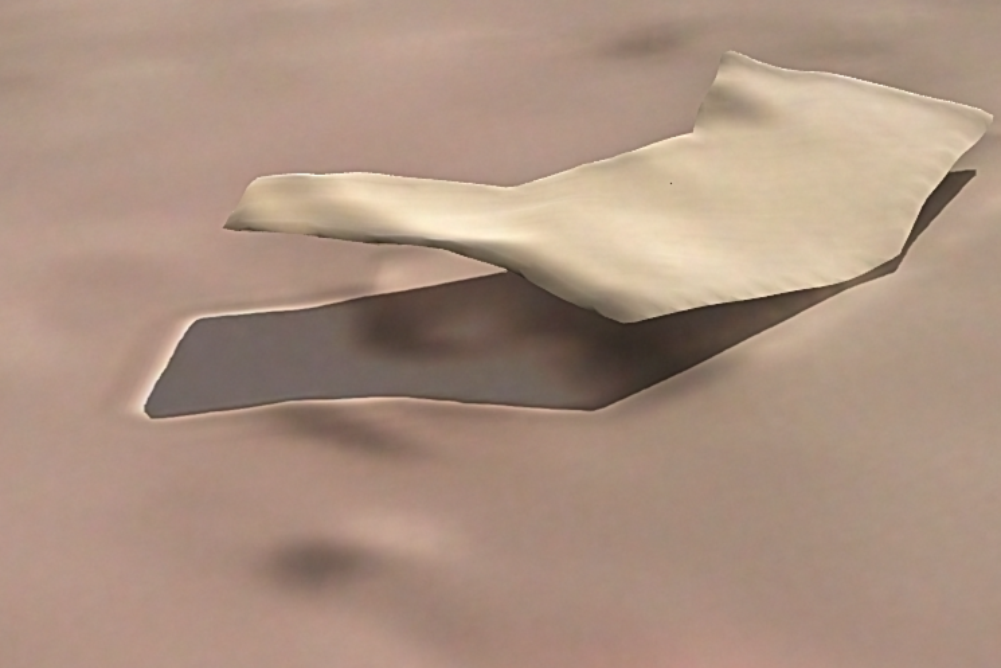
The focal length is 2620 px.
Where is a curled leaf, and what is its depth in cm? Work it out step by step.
Position in the image: (766, 207)
Opposite edges: (375, 244), (987, 128)
Span in the image = sqrt((987 - 375)^2 + (244 - 128)^2) = 623 px
Actual span: about 10.0 cm
Depth = focal length * actual span / span in the image = 2620 * 10.0 / 623 = 42.1 cm
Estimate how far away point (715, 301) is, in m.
0.385
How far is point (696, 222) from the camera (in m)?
0.404
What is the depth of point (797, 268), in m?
0.395
